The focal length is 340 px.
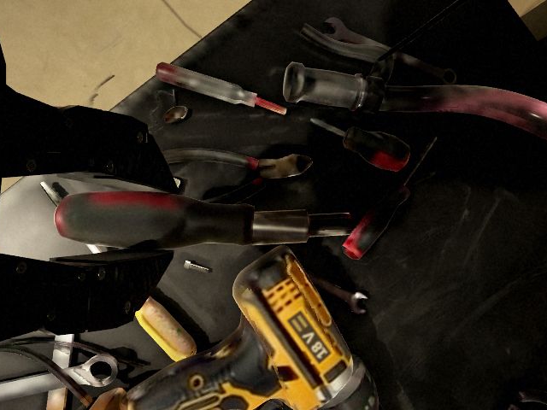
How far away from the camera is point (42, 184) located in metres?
0.278

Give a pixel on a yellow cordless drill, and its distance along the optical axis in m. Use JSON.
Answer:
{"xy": [294, 355], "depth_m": 0.249}

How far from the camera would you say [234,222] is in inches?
7.47

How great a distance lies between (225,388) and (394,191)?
0.702 feet

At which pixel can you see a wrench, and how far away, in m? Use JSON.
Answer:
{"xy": [2, 389], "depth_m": 0.270}

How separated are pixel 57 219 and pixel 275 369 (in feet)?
0.572

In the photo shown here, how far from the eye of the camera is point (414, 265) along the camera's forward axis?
1.082ft

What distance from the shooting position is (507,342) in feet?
1.120

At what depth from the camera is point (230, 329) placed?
304 mm

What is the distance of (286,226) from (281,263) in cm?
6.9

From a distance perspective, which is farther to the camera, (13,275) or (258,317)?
(258,317)

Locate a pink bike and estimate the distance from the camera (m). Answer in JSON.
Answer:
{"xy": [509, 106], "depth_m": 0.251}

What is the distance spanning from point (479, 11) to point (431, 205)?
21.1cm

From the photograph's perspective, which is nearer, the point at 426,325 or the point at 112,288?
the point at 112,288

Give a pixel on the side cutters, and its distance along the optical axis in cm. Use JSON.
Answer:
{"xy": [285, 165], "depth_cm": 30.3}

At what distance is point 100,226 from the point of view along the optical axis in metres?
0.183

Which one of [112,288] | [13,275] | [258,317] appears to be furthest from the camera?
[258,317]

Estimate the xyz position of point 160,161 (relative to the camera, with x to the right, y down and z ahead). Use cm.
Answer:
(-5.9, -2.3, 18.5)

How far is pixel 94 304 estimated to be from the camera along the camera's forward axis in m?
0.133

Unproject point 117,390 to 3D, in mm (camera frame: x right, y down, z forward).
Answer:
(-116, 138, 263)

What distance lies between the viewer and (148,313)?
276mm
